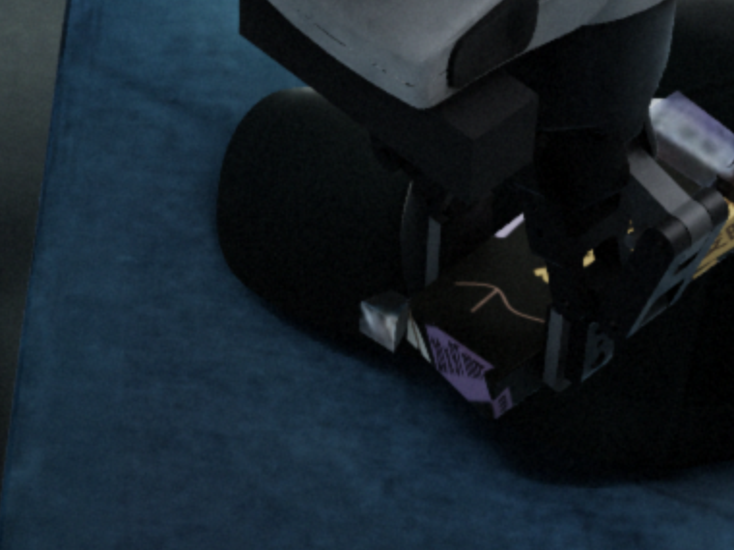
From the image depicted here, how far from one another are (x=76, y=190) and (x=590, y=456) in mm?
247

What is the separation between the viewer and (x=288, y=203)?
133.0 centimetres

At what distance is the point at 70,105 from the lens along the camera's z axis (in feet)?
4.556

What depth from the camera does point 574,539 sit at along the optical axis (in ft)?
4.020

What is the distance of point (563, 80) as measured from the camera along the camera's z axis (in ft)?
3.081

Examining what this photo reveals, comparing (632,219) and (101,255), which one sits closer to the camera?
(632,219)

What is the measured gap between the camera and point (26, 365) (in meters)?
1.266

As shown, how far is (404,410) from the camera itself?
1.269m

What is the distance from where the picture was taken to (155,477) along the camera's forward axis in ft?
4.028

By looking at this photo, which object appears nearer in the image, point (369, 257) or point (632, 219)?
point (632, 219)

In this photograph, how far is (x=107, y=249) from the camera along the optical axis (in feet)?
4.336

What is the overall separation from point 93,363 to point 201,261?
0.075 m

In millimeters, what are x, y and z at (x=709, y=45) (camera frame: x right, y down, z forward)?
(126, -84, 1239)

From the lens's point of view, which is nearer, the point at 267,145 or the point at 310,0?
the point at 310,0

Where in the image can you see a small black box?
(503,300)

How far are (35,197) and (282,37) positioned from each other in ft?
5.258

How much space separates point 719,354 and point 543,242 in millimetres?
237

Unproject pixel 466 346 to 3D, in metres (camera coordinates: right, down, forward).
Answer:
(0.031, 0.022, 1.046)
